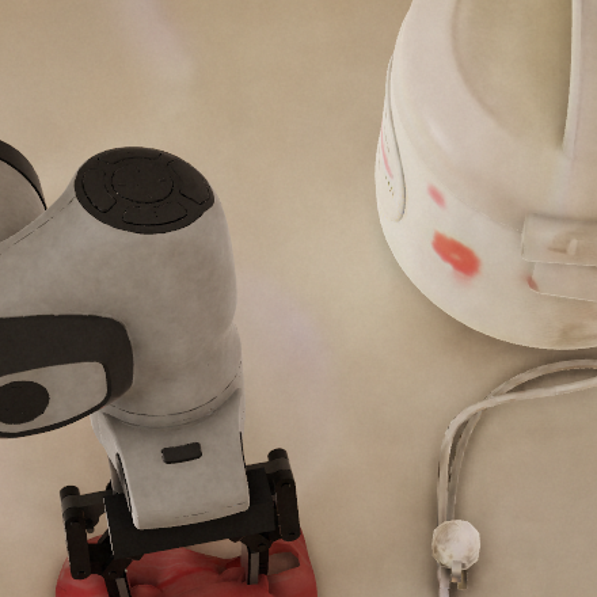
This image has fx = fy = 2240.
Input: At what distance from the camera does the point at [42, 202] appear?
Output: 4.0ft
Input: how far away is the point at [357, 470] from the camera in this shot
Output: 4.8ft
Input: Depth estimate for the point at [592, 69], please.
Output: 4.3ft
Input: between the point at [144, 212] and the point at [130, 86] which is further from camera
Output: the point at [130, 86]
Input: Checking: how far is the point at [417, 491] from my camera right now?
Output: 4.7ft
